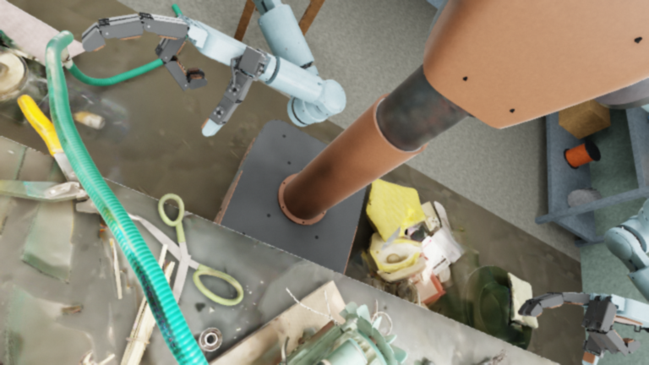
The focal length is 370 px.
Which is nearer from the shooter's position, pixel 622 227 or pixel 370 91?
pixel 622 227

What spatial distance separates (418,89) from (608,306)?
50.5 cm

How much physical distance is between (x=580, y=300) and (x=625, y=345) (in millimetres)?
91

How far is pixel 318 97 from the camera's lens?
25.25 inches

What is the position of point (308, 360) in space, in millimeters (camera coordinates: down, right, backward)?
(235, -22, -487)

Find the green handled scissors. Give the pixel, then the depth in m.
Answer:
(182, 255), 0.580 m

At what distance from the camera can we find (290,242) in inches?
48.96

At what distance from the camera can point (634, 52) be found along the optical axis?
1.520 ft

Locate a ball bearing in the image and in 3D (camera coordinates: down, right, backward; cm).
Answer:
[215,343], at (24.2, -16.5, -55.5)

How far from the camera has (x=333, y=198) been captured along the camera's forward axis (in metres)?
1.08

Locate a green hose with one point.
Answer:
(122,229)

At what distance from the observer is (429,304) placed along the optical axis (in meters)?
1.63

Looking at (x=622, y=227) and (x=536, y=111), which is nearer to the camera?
(x=536, y=111)

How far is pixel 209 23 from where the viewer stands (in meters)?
1.74

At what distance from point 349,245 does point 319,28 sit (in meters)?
1.30

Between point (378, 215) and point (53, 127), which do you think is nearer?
point (53, 127)

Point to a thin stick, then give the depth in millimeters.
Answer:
(115, 261), 540 millimeters

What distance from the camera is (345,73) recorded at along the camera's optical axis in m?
2.02

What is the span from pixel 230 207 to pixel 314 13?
0.89 metres

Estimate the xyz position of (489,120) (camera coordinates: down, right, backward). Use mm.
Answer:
(-106, 283, -631)

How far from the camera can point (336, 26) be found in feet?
6.95
